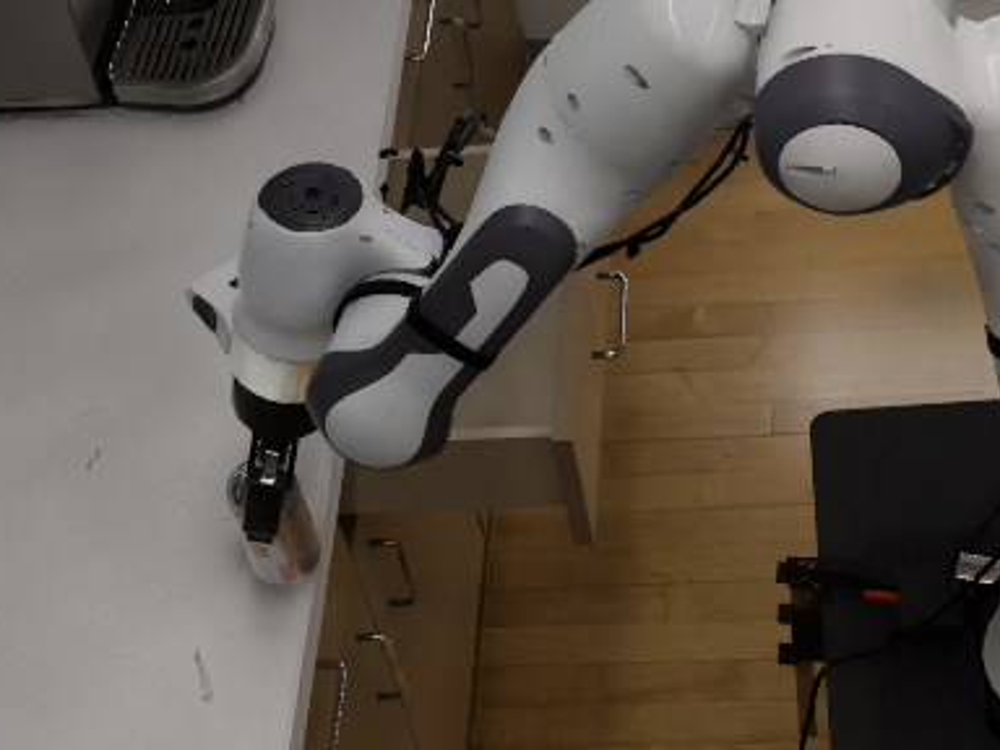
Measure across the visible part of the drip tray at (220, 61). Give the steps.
True span ≈ 15.1 cm
Edge pixels: (112, 57), (264, 57)
Apparent span = 264 − 112 = 152 px
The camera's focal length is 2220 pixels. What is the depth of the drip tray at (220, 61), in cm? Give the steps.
Depth = focal length × true span ÷ apparent span = 2220 × 15.1 ÷ 152 = 220.5 cm
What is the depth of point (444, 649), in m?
2.480
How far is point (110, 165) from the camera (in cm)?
217.1
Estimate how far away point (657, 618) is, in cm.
275.9
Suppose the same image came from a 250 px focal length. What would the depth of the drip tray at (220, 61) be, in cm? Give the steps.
Depth = focal length × true span ÷ apparent span = 250 × 15.1 ÷ 152 = 24.8 cm
